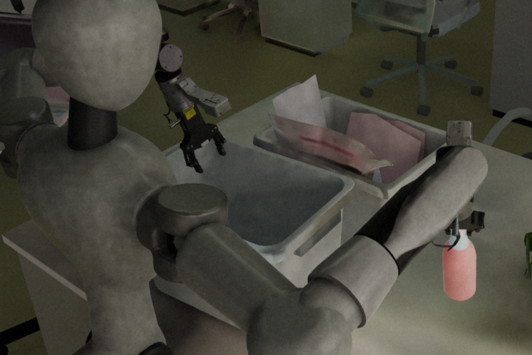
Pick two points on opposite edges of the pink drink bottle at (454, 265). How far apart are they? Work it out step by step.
True span ~ 6.0 cm
Opposite edges: (442, 265), (475, 265)
Span in the image = 475 - 442 = 33 px
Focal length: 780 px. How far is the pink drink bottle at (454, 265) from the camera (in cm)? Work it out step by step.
Distance = focal length * true span / span in the image = 780 * 6.0 / 33 = 141.8 cm
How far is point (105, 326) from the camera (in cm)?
137.8
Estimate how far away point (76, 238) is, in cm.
120.7
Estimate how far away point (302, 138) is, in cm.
176.0
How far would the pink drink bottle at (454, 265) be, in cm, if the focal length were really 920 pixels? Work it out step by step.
Distance = focal length * true span / span in the image = 920 * 6.0 / 33 = 167.3 cm
